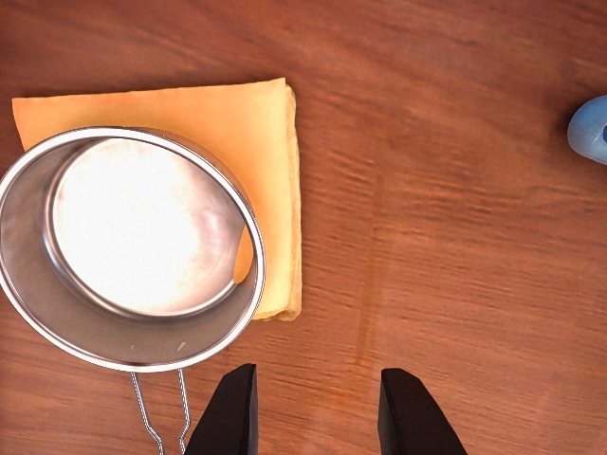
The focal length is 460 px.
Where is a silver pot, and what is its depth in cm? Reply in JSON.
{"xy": [83, 215], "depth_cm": 18.9}
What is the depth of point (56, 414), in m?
0.24
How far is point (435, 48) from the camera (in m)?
0.17
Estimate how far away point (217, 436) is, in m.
0.12
